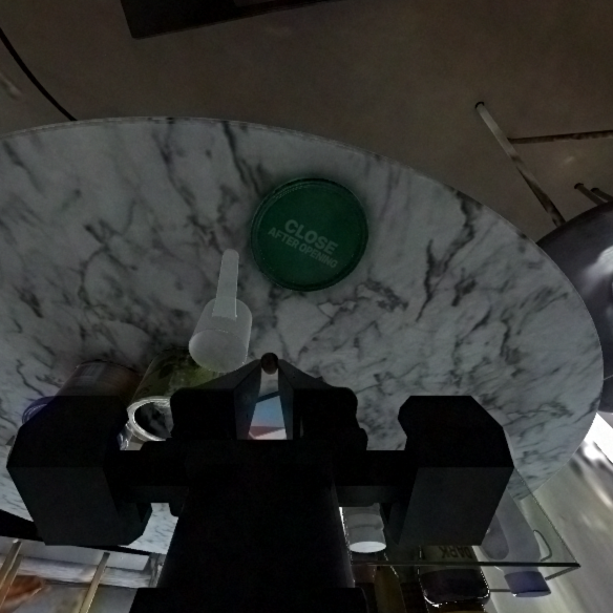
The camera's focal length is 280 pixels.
Could you check which is nearer to the camera, the spot at (302, 476) or the translucent white plastic scoop @ (212, 335)?
Should be the spot at (302, 476).

How far is the green lid @ (300, 223) from where the picture was taken?
Estimated at 20.1 centimetres.

Measure how much further back the spot at (425, 244) is relative to the spot at (128, 482).
Estimated 12.4 centimetres.

please estimate depth for the spot at (246, 195)
It's about 19.2 centimetres away.

